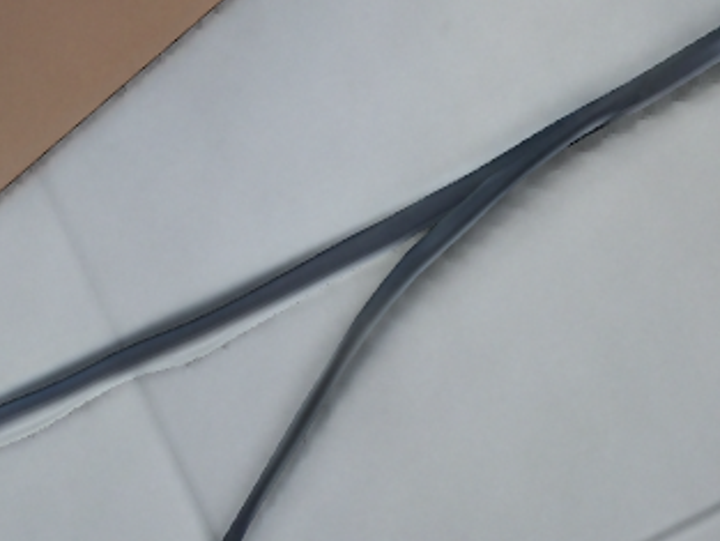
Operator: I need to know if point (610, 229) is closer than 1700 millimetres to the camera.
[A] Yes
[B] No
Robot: A
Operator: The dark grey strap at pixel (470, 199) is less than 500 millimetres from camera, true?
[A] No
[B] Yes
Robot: A
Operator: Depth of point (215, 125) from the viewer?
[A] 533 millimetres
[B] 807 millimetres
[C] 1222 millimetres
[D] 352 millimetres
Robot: B
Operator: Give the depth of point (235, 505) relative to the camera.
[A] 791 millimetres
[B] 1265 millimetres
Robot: A
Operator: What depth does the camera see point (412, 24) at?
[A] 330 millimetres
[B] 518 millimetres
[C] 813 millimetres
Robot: C
